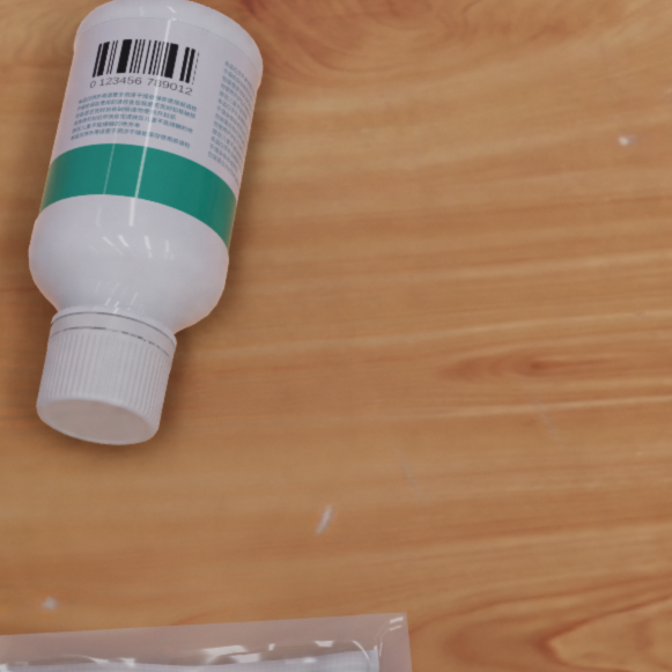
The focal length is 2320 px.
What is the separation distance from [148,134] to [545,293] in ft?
0.351

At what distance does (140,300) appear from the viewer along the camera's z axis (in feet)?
1.685

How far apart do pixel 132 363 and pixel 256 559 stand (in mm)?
56

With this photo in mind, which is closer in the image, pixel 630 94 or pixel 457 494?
pixel 457 494

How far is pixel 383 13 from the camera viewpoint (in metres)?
0.589

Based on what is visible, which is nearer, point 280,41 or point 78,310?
point 78,310

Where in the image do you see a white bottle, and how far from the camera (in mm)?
[177,138], 521 mm

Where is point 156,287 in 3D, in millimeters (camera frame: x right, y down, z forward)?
(-40, -11, 514)

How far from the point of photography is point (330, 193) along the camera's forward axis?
56.7 centimetres

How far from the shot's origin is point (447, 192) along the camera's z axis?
1.868 ft

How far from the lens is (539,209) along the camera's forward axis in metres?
0.569

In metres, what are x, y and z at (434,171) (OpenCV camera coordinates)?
(0.024, -0.040, 0.571)

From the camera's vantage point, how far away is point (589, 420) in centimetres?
54.8

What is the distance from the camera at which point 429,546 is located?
0.532m

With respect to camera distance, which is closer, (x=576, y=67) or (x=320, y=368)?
(x=320, y=368)

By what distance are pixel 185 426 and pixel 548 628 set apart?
9.5 centimetres

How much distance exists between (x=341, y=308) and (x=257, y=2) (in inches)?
3.43

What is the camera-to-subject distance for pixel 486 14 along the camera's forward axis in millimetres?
591
